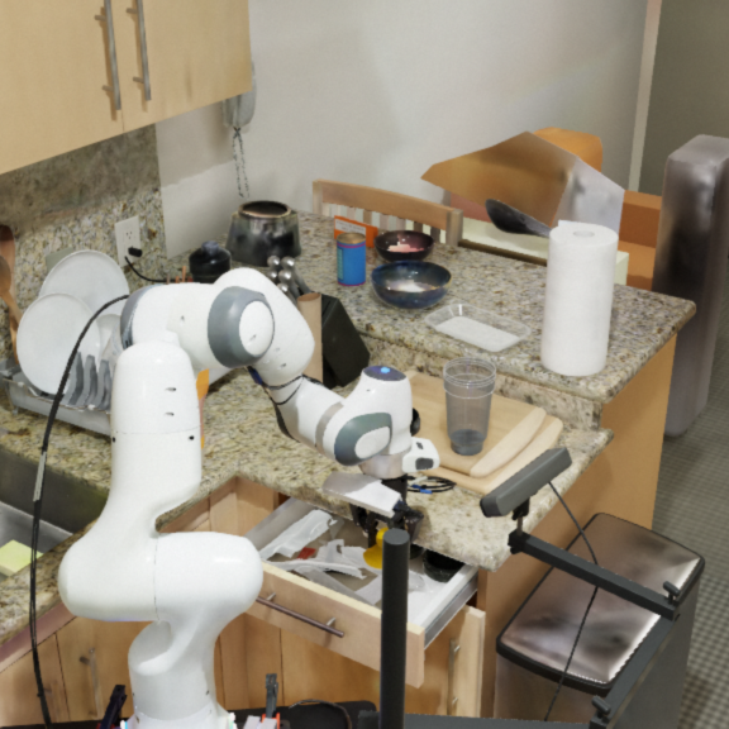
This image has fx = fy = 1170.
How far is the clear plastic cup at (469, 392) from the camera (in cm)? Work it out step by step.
True size ≈ 18.8 cm
Endpoints: (469, 356), (469, 455)
Apparent size = 455 − 356 = 99 px
Depth = focal length × true size ÷ apparent size = 1170 × 18.8 ÷ 99 = 222.2 cm
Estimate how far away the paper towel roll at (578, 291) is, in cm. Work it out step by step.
True size ≈ 30.8 cm
Endpoints: (570, 375), (585, 222)
Apparent size = √((585 − 570)² + (375 − 222)²) = 154 px
Depth = focal length × true size ÷ apparent size = 1170 × 30.8 ÷ 154 = 234.0 cm
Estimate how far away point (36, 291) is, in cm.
254.1
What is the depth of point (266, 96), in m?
3.08
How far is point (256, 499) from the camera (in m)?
2.33
